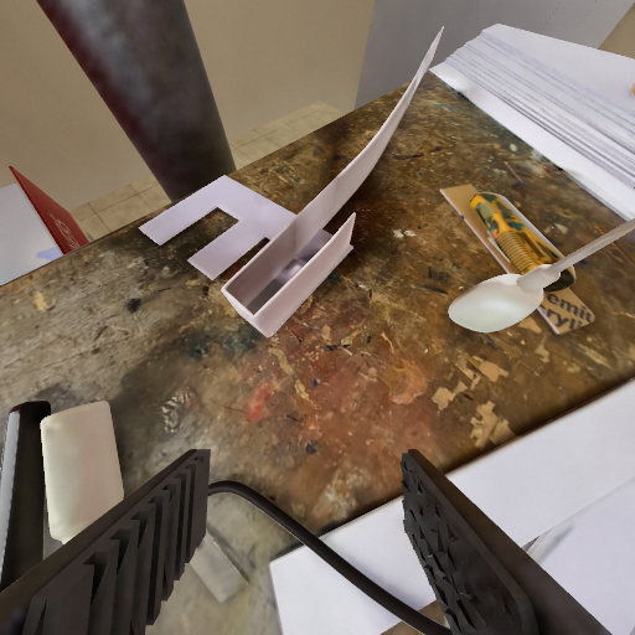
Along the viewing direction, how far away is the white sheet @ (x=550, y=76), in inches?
15.5
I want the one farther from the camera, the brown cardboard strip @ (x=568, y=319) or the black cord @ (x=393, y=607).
brown cardboard strip
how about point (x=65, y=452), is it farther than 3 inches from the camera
Yes.
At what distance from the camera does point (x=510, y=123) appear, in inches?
13.8
